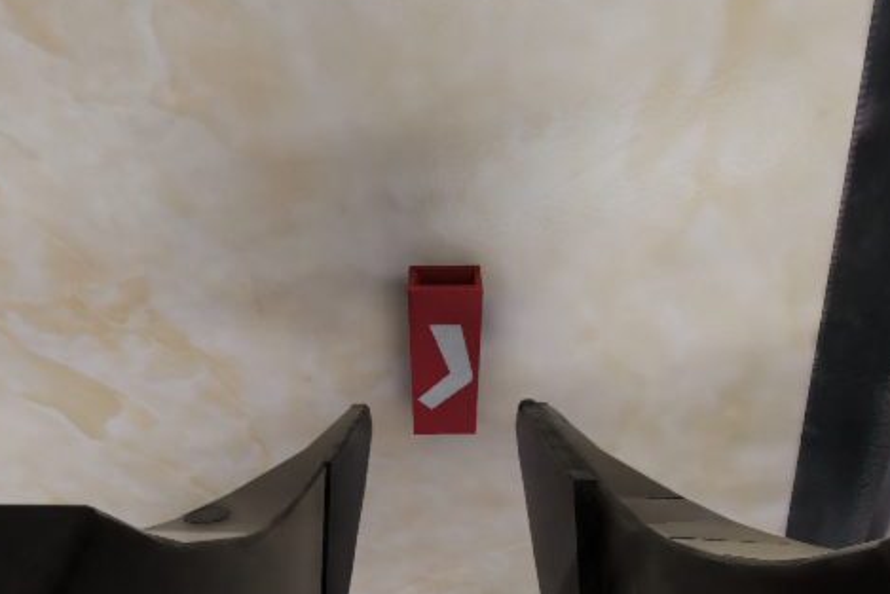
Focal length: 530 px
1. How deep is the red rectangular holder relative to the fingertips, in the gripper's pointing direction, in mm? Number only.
14
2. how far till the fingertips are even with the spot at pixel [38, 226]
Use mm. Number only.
34
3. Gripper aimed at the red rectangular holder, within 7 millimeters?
no
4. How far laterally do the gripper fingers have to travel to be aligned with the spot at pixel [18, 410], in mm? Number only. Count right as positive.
-152
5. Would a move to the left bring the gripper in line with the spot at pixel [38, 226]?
yes
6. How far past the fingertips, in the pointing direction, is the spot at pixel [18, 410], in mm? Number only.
21
